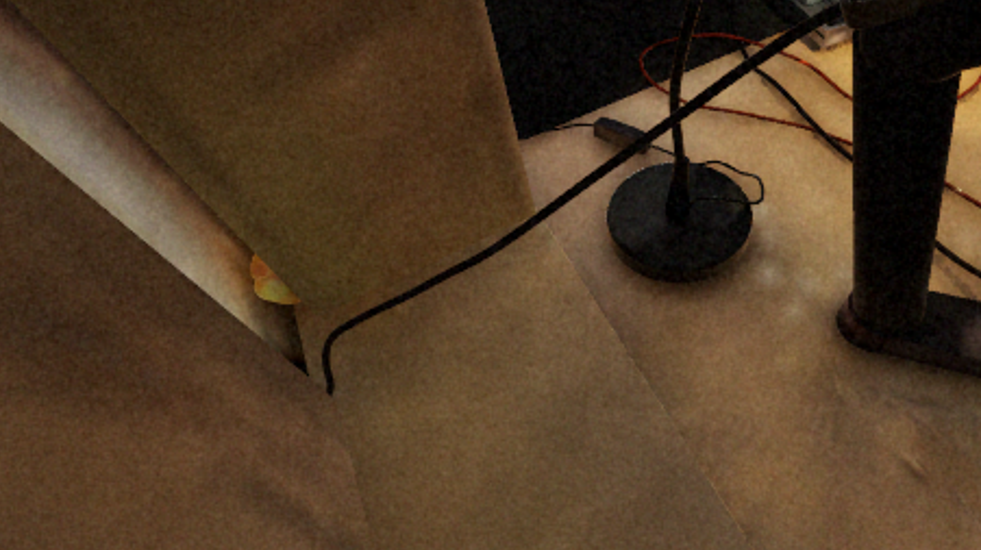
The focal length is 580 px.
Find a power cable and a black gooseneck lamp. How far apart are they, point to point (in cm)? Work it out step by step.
Power cable: at (799, 33), depth ≈ 26.2 cm
Black gooseneck lamp: at (703, 240), depth ≈ 48.1 cm
Gap in the image plane ≈ 10.2 cm
Depth gap = 48.1 − 26.2 = 21.9 cm
Distance = √(gap in the image plane² + depth gap²) = √(10.2² + 21.9²) = 24.2 cm
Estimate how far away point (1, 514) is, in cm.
15.7
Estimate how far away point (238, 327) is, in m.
0.36
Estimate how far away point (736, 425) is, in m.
0.42
